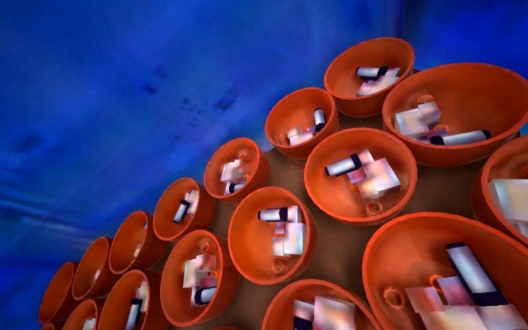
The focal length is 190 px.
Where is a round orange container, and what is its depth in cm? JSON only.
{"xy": [303, 118], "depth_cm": 17.6}
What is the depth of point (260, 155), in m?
0.147
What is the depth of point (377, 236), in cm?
8.7
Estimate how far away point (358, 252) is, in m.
0.116
